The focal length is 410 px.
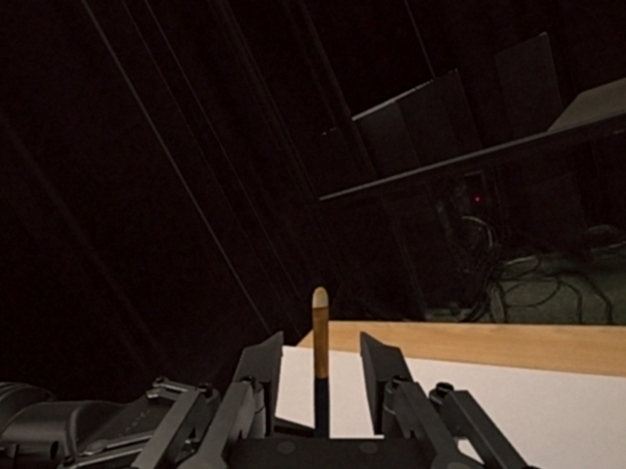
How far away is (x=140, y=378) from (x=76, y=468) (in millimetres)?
1364

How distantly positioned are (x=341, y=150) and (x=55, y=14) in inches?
43.36

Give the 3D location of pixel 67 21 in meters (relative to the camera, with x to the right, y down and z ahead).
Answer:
(-0.811, -0.706, 1.362)

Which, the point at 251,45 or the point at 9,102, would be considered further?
the point at 251,45

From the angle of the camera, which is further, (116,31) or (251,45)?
(251,45)

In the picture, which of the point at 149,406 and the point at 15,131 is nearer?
the point at 149,406

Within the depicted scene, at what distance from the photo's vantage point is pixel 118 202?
1.385m

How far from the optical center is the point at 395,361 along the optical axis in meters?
0.147

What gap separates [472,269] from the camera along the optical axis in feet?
6.314

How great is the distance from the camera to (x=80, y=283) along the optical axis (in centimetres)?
130.1

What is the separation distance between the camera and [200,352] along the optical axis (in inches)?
59.61

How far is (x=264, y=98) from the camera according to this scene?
1510 millimetres

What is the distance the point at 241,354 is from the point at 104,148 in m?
0.898

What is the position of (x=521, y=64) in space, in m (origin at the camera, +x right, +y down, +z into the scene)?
(0.795, -0.649, 1.565)

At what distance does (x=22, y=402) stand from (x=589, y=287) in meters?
1.826

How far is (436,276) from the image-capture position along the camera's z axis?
1.729 meters

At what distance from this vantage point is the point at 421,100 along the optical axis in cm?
179.6
